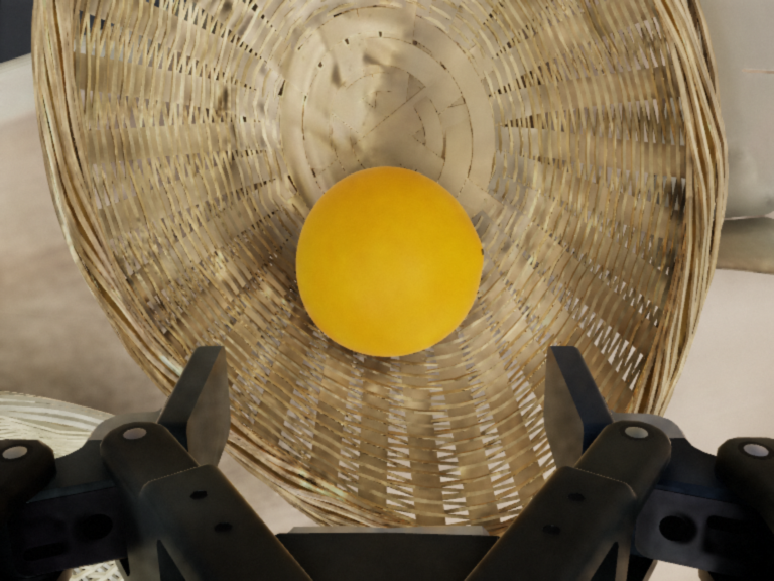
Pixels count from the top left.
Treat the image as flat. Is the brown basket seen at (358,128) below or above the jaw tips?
Above
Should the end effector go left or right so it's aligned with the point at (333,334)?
Left
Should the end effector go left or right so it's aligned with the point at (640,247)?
Right
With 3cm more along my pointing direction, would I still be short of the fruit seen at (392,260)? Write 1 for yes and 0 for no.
1
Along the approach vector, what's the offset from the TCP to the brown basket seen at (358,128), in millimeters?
96mm
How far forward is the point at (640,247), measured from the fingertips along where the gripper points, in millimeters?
62mm
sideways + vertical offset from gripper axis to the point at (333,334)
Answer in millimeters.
Left 16mm / down 14mm
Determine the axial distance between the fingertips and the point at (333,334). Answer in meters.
0.053m
